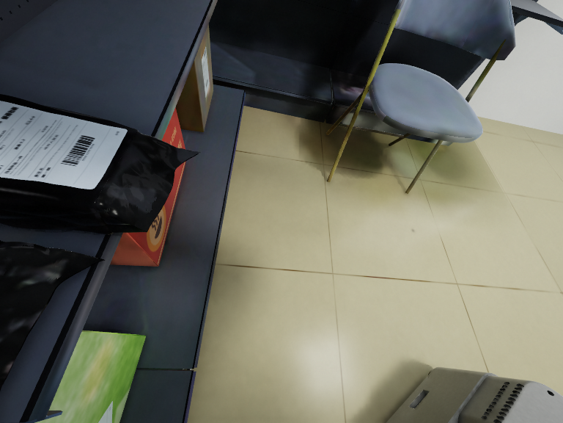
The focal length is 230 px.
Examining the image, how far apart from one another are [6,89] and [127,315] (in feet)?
1.757

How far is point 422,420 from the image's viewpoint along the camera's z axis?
622 millimetres

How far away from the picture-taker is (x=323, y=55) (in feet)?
4.617

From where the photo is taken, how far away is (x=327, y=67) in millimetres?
1464

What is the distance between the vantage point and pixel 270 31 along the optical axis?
132.1 cm

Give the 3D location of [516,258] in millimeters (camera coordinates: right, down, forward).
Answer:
(1236, 245, 1191)

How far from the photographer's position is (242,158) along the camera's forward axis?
1171 millimetres

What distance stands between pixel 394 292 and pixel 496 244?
73.3cm

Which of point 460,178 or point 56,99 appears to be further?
point 460,178

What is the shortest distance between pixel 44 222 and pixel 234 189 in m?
0.843

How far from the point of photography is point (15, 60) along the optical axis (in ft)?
1.202

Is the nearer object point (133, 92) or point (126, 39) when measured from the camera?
point (133, 92)

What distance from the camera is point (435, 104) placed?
0.870 meters

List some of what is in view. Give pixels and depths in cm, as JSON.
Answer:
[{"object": "black parcel", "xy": [103, 197], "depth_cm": 22.4}, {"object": "chair", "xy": [484, 28], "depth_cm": 86.5}]

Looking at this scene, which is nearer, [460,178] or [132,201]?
[132,201]

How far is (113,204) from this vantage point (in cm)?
23.0

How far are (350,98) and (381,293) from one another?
3.583 feet

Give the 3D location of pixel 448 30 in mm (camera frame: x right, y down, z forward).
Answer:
(680, -737, 924)
